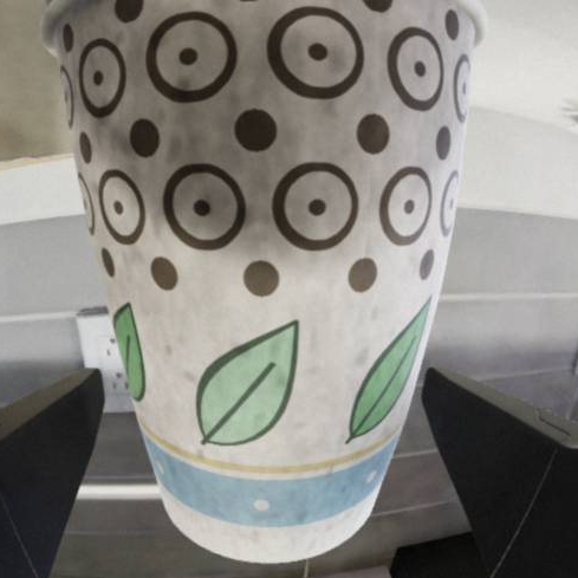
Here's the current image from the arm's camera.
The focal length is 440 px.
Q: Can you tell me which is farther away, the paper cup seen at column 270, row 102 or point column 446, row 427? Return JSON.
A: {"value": "point column 446, row 427"}
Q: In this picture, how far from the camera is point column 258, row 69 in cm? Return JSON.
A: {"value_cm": 5}
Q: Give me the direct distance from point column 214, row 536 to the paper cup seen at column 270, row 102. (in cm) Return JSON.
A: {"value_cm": 8}
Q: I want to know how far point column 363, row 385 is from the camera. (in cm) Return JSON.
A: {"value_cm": 7}
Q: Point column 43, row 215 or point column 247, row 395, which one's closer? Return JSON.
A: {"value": "point column 247, row 395"}
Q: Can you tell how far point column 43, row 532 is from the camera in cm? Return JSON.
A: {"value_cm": 7}
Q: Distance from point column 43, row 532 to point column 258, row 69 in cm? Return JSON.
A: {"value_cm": 9}
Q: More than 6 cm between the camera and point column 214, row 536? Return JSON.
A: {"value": true}
